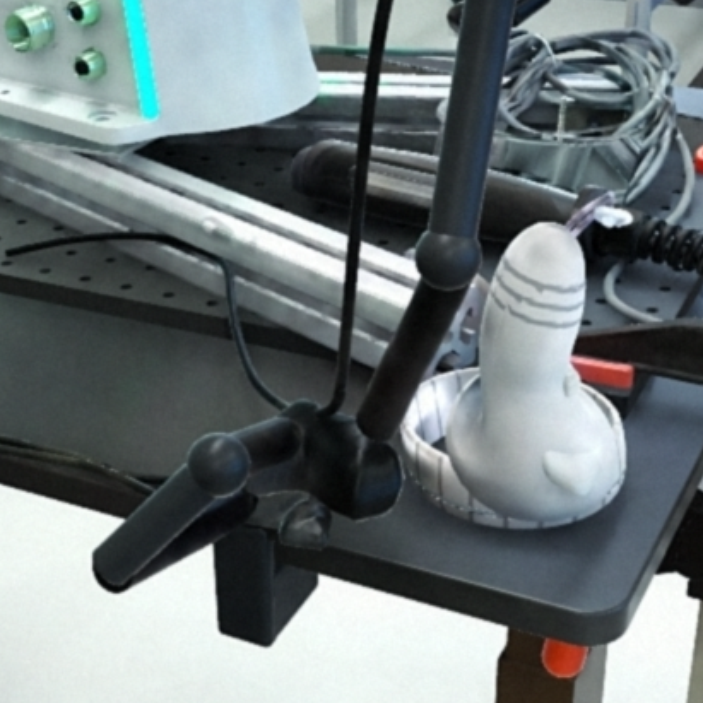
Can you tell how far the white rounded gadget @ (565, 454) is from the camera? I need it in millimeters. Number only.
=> 581
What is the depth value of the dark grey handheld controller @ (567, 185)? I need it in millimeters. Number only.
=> 830
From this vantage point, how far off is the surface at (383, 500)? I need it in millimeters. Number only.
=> 557
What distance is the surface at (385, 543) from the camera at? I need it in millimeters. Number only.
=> 600
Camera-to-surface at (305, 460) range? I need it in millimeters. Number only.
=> 570
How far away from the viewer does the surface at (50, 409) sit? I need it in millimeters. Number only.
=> 694
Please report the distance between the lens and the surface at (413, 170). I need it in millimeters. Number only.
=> 821
